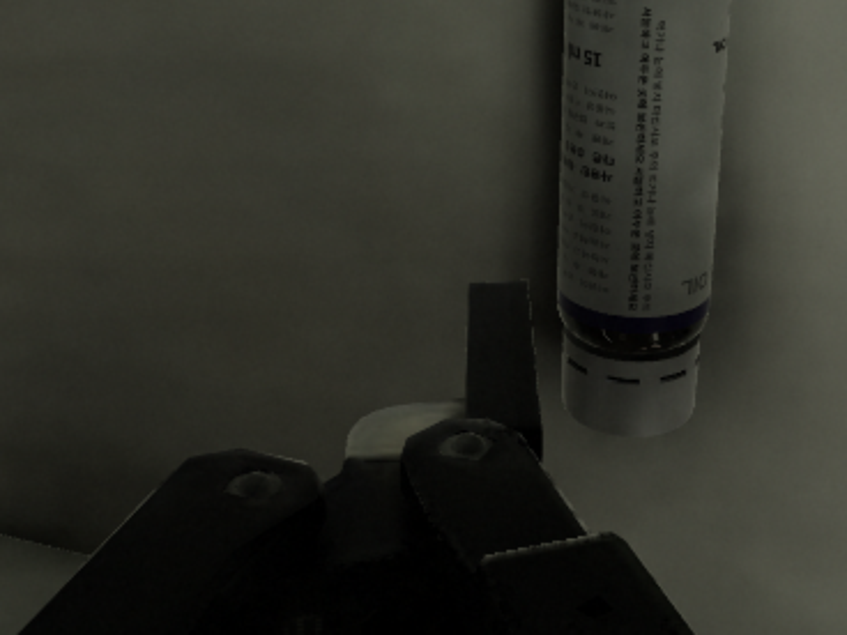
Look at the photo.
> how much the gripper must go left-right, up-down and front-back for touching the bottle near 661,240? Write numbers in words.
left by zero centimetres / up by zero centimetres / forward by three centimetres
